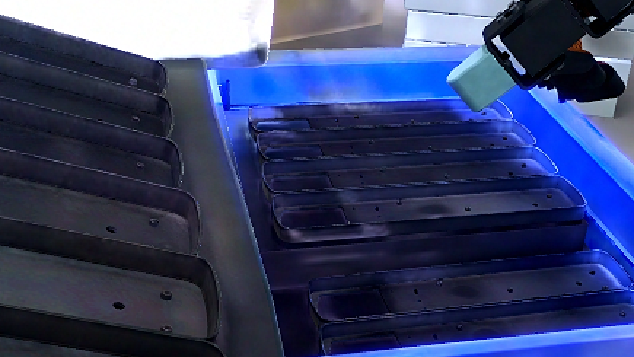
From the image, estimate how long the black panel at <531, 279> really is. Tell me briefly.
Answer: 35.0 centimeters end to end.
